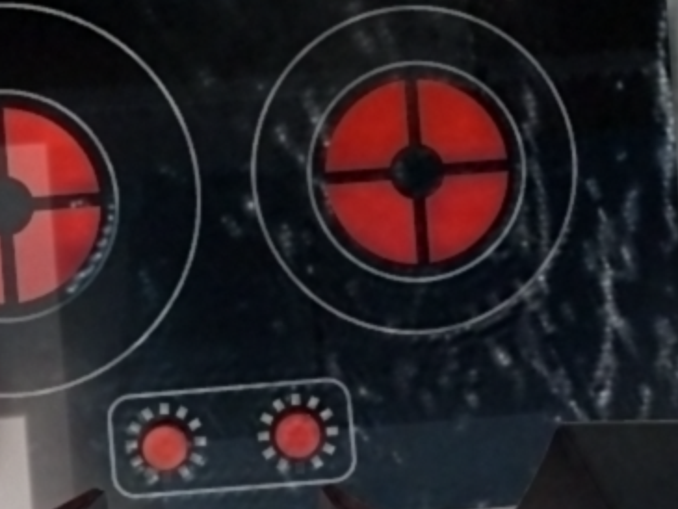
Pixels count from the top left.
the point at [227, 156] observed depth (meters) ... 0.22
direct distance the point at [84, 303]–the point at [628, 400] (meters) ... 0.16
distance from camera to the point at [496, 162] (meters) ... 0.23
